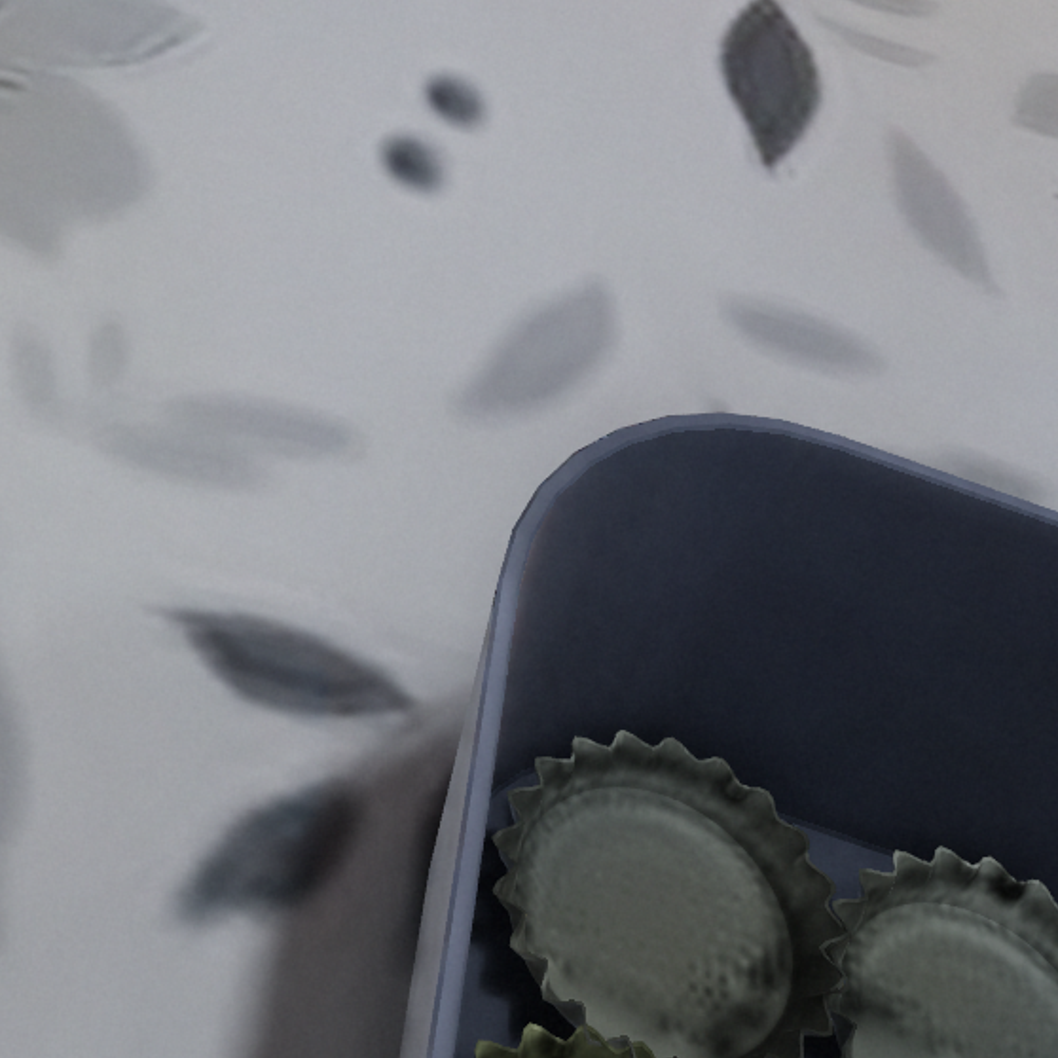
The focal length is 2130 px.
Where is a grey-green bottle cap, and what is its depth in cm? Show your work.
Pixel: (723, 954)
Edges: (536, 776), (803, 1043)
Span in the image = sqrt((803 - 536)**2 + (1043 - 776)**2) = 378 px
Real span ~ 3.0 cm
Distance = focal length * real span / span in the image = 2130 * 3.0 / 378 = 16.9 cm
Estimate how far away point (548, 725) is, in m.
0.190
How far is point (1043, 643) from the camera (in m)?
0.183
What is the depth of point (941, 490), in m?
0.176
